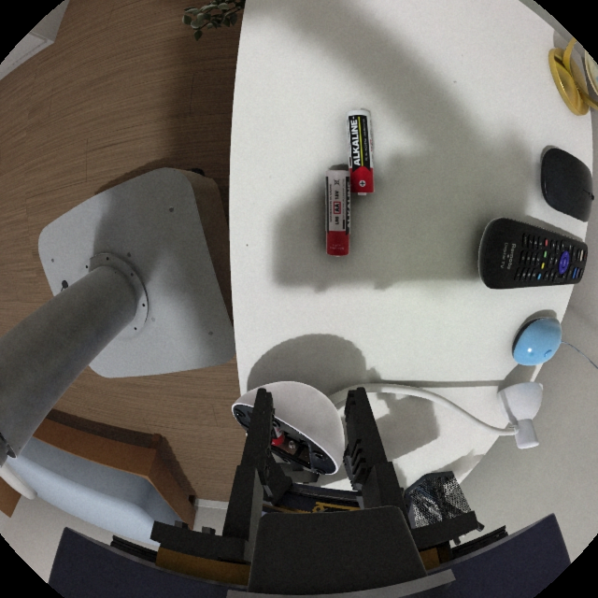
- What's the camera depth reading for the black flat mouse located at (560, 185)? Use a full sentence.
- The z-distance from the camera to the black flat mouse located at (560, 185) is 12.6 cm.
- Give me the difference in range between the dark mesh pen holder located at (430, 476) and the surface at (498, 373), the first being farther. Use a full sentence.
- The additional distance from the camera to the dark mesh pen holder located at (430, 476), beyond the surface at (498, 373), is 6.8 cm.
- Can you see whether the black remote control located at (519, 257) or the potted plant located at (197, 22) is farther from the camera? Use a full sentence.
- Of the black remote control located at (519, 257) and the potted plant located at (197, 22), the camera is farther from the potted plant.
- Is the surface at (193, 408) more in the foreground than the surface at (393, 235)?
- no
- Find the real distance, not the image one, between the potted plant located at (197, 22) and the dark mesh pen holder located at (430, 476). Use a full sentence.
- The segment joining the potted plant located at (197, 22) and the dark mesh pen holder located at (430, 476) has a length of 75.9 cm.
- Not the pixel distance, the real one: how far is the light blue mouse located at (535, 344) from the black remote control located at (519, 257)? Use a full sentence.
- Going straight from the light blue mouse located at (535, 344) to the black remote control located at (519, 257) covers 10.6 cm.
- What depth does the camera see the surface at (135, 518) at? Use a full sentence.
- From the lens, the surface at (135, 518) is about 83.6 cm away.
